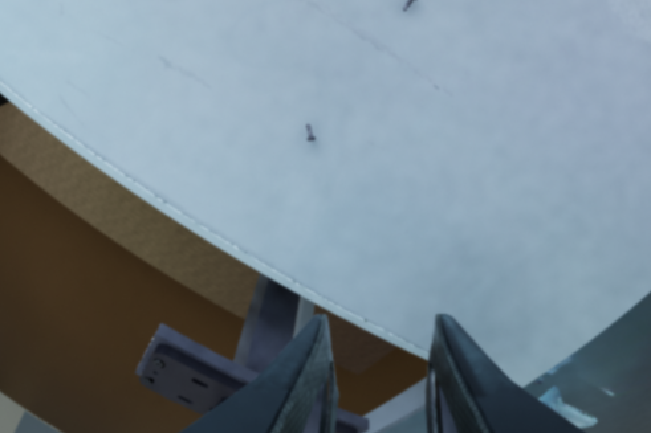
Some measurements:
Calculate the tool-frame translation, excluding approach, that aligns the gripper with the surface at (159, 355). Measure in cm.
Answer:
16.5 cm left, 14.3 cm down.
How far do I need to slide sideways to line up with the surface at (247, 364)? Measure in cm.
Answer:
11.4 cm left.
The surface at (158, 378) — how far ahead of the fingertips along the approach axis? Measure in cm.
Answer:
10.7 cm.
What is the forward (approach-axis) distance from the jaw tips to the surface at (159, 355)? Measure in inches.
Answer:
4.1 in.
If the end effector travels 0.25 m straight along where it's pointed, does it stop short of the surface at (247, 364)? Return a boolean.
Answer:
False
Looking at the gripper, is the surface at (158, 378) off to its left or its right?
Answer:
Left.
